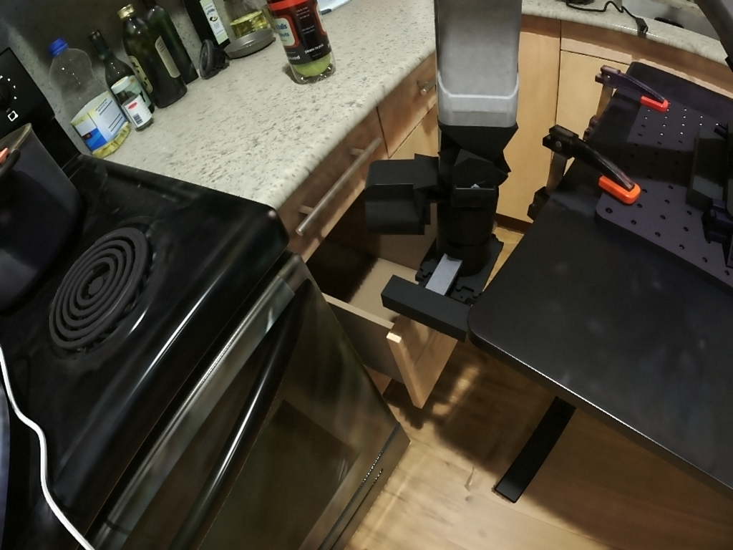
Looking at the olive oil bottle at <157, 71> and the shallow metal dish at <240, 51>, the camera sits closer to the olive oil bottle.
For the point at <259, 333> versus the point at <496, 103>, the deeper object is the point at <259, 333>.
distance from the tennis ball can at <291, 27> to the plastic oil jug at <101, 112> is roughly 43.4 cm
Between the point at <304, 349> and the plastic oil jug at <101, 112>, the nearer to the camera turns out to be the point at <304, 349>.
Between the point at <671, 405> and the tennis ball can at <291, 27>, the greater distance from the camera belongs to the tennis ball can at <291, 27>.
A string stretched from the point at <259, 333> to the point at <304, 349> would measure 8.5 cm.
The camera sees the point at <490, 84> at a depth of 21.8 cm.
From the lens, the point at <515, 471> is about 82.9 cm away.
